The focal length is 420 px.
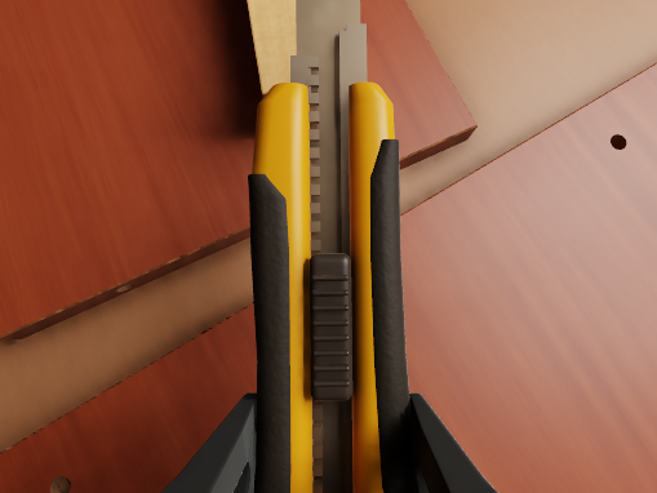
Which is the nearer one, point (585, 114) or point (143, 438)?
point (143, 438)

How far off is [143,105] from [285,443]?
0.563ft

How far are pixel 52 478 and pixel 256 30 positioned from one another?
0.195m

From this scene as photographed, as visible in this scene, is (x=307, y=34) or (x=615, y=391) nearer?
(x=307, y=34)

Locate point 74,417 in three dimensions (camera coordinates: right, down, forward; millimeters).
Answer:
(-104, 69, 178)

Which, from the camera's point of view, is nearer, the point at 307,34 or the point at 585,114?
the point at 307,34

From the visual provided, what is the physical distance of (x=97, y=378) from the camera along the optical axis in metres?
0.198

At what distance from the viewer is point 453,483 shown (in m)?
0.071

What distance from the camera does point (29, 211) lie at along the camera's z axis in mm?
193

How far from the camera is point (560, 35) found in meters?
0.229

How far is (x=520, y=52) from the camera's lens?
0.227 metres

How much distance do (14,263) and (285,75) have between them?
14.4cm

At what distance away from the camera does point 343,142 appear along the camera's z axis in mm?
105

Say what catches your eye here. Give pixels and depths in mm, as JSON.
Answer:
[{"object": "yellow utility knife", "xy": [311, 364], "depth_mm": 98}]

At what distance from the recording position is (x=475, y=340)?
183 mm

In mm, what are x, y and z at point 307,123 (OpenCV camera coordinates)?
(-5, -31, 104)

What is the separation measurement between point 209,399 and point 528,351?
0.137 m

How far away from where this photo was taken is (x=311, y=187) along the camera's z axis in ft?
0.344
